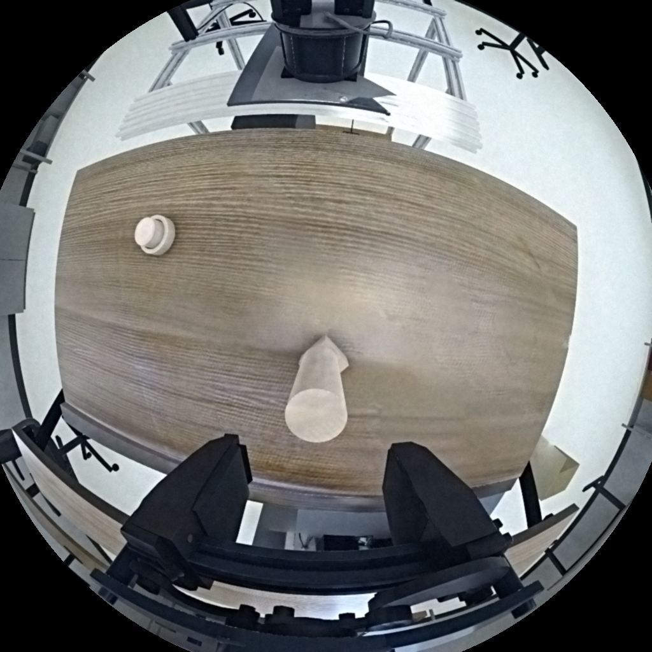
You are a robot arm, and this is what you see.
Identify the one closer to the camera: the light wooden ring at (x=169, y=235) or the tall light wooden cylinder at (x=305, y=408).

Closer: the tall light wooden cylinder

Okay, the short light wooden cylinder at (x=146, y=229) versus point (x=516, y=468): which one's closer to the camera?

The short light wooden cylinder at (x=146, y=229) sits closer.

Distance of point (x=358, y=155) from the lens?

Around 19.9 cm.

How much distance lies between the light wooden ring at (x=169, y=235) and the tall light wooden cylinder at (x=305, y=408), point to point?

I'd say 21.6 cm.

Which one is more in the foreground, point (x=160, y=144) or point (x=85, y=409)?

Point (x=160, y=144) is in front.

Tell me the distance between the camera and point (x=358, y=437).

Depth: 23.8 cm.

How much distance separates the camera from point (x=191, y=184)?

20.1 cm or so.

